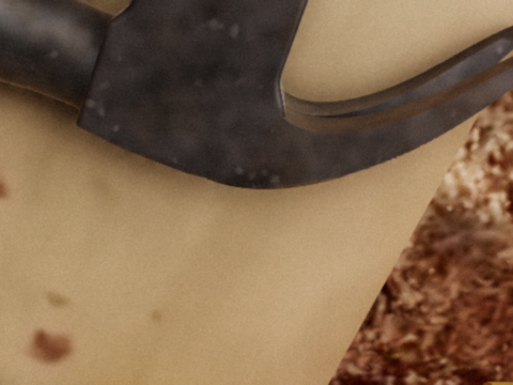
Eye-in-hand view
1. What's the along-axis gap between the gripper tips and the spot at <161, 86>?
2.9 inches
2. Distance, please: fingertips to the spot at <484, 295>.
15.8 inches
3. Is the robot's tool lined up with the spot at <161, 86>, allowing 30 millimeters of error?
yes
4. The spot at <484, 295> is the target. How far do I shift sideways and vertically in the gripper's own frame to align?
right: 6.7 inches, down: 8.5 inches
